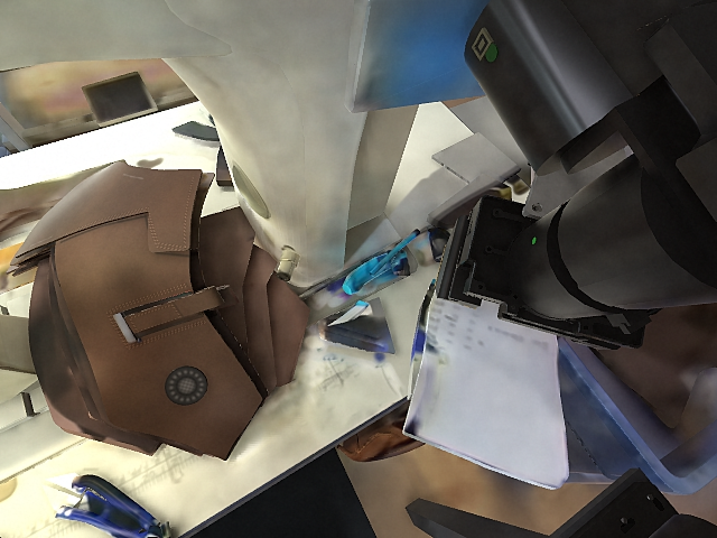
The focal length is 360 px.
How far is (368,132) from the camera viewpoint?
0.955ft

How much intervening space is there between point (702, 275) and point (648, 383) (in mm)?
671

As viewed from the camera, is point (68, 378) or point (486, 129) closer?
point (68, 378)

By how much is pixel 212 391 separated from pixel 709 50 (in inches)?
13.81

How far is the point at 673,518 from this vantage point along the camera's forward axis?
0.217 m

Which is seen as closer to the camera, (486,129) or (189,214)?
(189,214)

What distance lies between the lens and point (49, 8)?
0.352ft

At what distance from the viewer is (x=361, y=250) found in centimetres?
43.4

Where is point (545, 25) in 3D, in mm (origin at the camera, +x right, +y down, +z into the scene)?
(61, -80, 119)

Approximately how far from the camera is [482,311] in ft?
0.963

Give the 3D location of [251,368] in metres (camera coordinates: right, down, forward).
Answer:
(-0.096, 0.089, 0.326)

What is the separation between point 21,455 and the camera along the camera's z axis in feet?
1.042

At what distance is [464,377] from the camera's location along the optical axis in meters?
0.256

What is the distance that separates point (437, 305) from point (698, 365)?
0.634m

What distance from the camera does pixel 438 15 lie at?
16.8cm

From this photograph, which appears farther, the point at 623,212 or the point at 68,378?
the point at 68,378

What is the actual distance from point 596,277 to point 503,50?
3.52 inches

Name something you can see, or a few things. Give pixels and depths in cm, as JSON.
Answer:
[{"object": "dark leather scrap", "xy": [371, 336], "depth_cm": 38.7}, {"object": "blue thread snips", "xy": [108, 516], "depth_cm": 29.9}, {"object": "flat grey square", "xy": [469, 158], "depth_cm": 52.6}]
